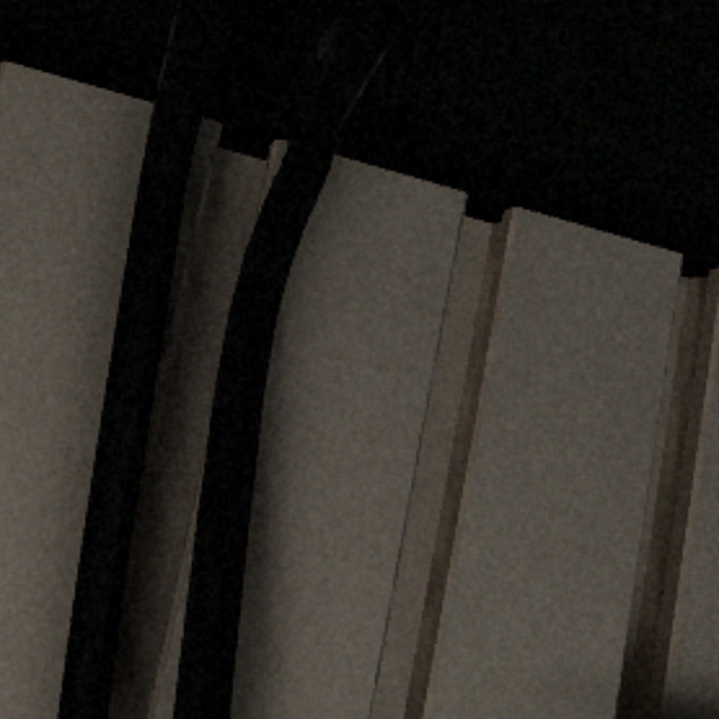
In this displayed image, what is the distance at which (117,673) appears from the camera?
0.13m

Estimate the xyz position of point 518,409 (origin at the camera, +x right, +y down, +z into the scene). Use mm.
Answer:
(24, 8, 134)

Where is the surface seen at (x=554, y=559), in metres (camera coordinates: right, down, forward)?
(0.030, 0.031, 0.135)

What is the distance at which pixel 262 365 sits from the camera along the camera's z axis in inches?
4.47

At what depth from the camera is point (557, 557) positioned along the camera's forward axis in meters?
0.14

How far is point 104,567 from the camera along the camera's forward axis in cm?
10.8

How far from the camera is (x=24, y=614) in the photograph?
11.1 cm

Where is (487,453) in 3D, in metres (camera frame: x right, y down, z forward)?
(0.019, 0.014, 0.133)

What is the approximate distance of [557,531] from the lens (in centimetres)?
13.6

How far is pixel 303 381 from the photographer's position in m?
0.12

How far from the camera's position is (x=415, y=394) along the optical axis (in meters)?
0.13

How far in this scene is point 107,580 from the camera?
0.11 meters
